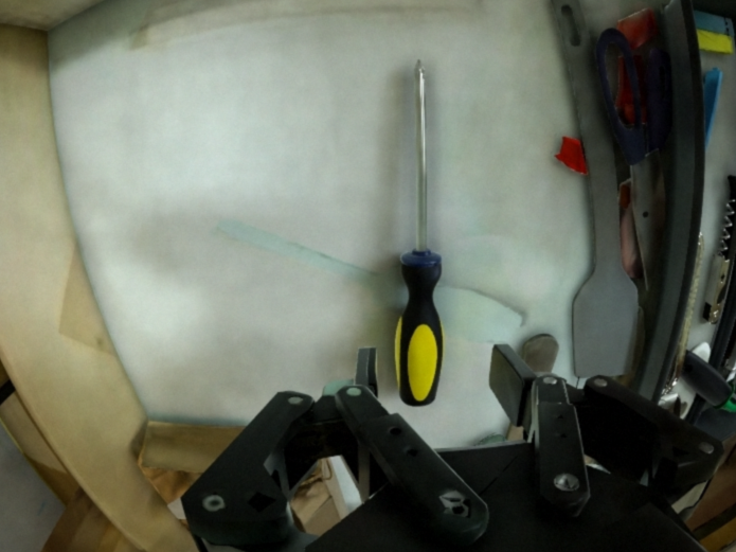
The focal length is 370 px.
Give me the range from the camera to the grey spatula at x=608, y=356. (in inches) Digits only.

9.0

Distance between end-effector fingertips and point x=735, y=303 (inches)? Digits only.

11.4

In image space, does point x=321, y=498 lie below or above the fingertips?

below

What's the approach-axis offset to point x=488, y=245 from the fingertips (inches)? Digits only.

2.1

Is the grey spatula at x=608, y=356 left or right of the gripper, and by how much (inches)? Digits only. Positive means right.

5.8

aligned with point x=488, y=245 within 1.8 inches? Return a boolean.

false

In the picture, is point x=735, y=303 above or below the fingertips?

above

